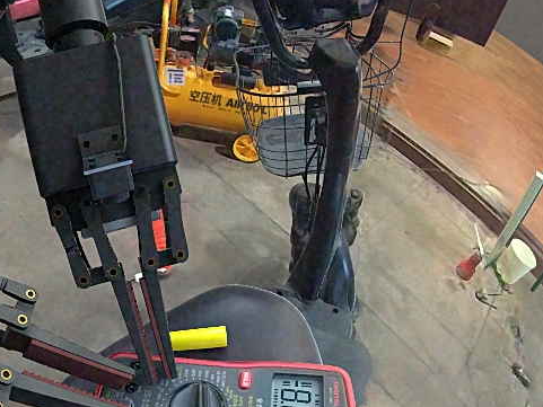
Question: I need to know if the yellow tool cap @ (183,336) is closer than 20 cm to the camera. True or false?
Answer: False.

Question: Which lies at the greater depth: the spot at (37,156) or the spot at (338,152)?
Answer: The spot at (338,152).

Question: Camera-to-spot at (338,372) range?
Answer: Around 29.1 cm.

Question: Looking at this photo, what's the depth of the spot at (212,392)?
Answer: Around 26.7 cm.

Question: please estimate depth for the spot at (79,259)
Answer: Around 24.0 cm.

